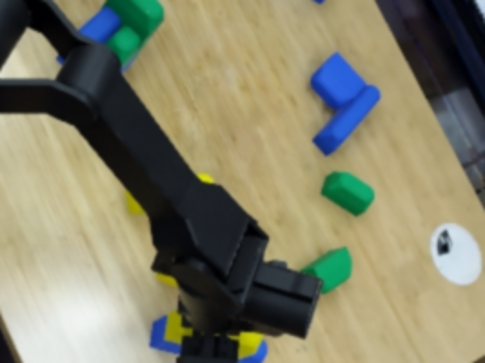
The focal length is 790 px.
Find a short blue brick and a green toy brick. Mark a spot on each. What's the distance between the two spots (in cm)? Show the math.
Short blue brick: at (333, 91), depth ≈ 111.6 cm
Green toy brick: at (355, 189), depth ≈ 106.6 cm
Gap in the image plane ≈ 14.4 cm
Depth gap = 111.6 − 106.6 = 5.0 cm
Straight-line distance = √(gap in the image plane² + depth gap²) = √(14.4² + 5.0²) = 15.2 cm
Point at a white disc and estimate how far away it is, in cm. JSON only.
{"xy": [456, 269], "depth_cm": 114.5}
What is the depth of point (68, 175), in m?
0.953
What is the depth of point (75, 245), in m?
0.930
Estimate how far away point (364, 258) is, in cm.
108.9
